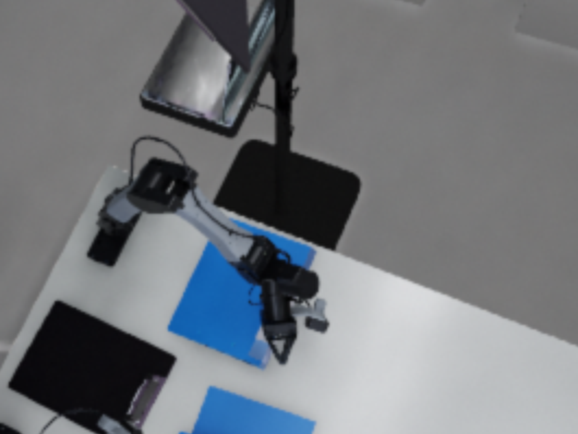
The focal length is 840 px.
**what depth is the surface at (236,79) at
Measure in feet. Answer in JSON.**
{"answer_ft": 6.1}

**Find the depth of the blue folder at (284,428). Measure in feet. Answer in JSON.**
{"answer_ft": 5.8}

**At what distance from the camera does the black clipboard at (62,345) appear, in feet? Answer in JSON.**
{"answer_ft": 6.0}

**What is the depth value of the surface at (123,330), in feet? Answer in JSON.**
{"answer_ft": 6.1}

